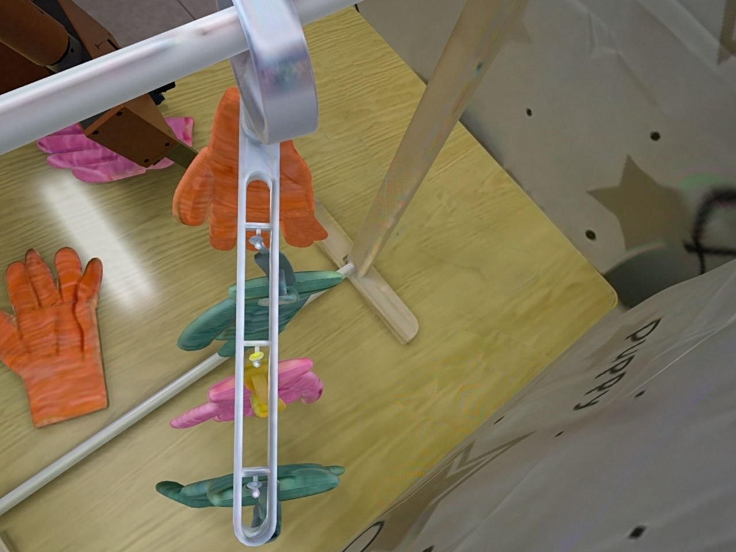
The teal glove at pixel [321, 482] is how far from the white plastic hanger at pixel [279, 76]?
A) 0.150 m
B) 0.100 m
C) 0.226 m
C
The clothes rack at pixel [403, 179] is how far from the orange glove at pixel [48, 367]?
A) 0.378 m
B) 1.146 m
C) 0.658 m
D) 1.996 m
A
The point at [269, 99] is how far from the point at [290, 289]?
A) 0.337 m
B) 0.518 m
C) 0.220 m
D) 0.143 m
D
The point at [70, 301] is how far from the point at [252, 191]?
A) 0.130 m
B) 0.602 m
C) 0.280 m
D) 0.061 m
C
